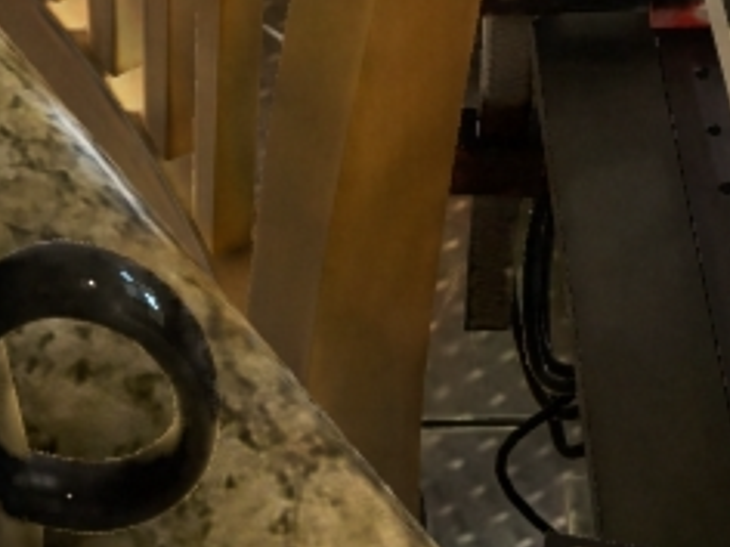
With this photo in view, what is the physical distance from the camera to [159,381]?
48.9 centimetres

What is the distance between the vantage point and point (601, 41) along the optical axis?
835 mm

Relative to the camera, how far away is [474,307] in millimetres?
988

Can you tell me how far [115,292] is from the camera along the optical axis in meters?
0.399

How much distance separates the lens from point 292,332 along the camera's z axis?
675 millimetres

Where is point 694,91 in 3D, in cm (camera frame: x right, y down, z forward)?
(11.1, -6.2, 81.7)

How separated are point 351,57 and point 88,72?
0.294 metres

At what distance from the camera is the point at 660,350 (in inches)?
29.69

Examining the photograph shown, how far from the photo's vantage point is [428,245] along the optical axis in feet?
2.187

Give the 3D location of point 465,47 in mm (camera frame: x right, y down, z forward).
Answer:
(26, -58, 613)

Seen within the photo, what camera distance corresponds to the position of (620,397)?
2.440ft

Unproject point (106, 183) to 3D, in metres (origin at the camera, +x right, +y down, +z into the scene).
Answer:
(-0.056, -0.020, 0.523)

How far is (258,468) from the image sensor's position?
0.476 m
